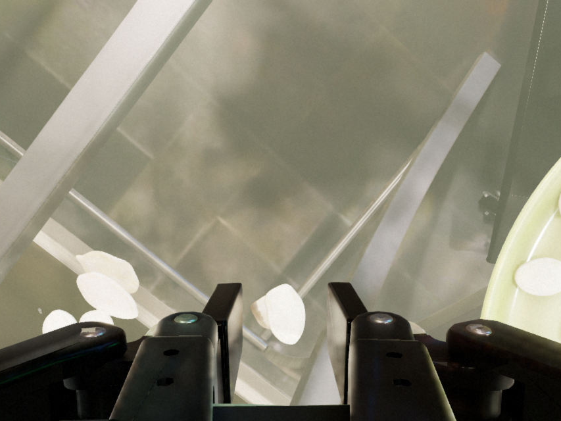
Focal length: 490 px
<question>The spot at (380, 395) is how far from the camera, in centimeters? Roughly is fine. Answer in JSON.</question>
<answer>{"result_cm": 6}</answer>
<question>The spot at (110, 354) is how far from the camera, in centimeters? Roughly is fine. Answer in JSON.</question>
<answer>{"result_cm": 9}</answer>
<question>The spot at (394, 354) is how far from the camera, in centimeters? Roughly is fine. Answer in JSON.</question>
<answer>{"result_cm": 7}</answer>
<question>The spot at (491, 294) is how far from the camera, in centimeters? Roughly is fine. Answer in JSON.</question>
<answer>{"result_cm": 14}</answer>
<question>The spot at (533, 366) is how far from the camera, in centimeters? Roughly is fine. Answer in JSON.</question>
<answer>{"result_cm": 8}</answer>
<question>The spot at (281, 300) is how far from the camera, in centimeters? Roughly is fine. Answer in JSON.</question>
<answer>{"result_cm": 15}</answer>
